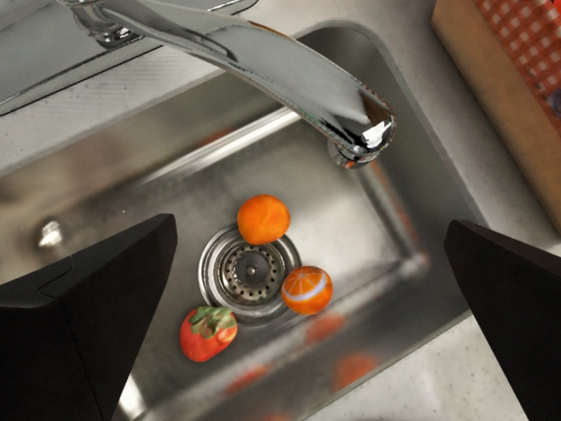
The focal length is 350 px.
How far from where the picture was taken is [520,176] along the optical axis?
28.9 centimetres

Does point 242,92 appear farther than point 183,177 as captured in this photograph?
No

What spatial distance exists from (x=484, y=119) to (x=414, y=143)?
6.1 cm

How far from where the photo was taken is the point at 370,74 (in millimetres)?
346

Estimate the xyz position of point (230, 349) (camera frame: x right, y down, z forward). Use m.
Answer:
(-0.058, 0.159, 0.394)

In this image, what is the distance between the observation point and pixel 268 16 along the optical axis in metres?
0.287

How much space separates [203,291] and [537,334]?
0.363 m

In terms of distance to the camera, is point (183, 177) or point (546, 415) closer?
point (546, 415)

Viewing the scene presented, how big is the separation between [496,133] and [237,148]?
267 mm

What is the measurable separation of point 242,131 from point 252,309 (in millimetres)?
211

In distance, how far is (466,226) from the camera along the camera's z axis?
10.0cm

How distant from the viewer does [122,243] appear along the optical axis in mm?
82

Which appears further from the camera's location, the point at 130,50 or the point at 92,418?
the point at 130,50

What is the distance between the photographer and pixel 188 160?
1.347 ft

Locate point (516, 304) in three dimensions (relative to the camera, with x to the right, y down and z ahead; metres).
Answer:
(0.055, 0.022, 0.080)

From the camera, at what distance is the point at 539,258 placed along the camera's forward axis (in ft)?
0.258

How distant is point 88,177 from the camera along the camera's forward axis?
0.356 m
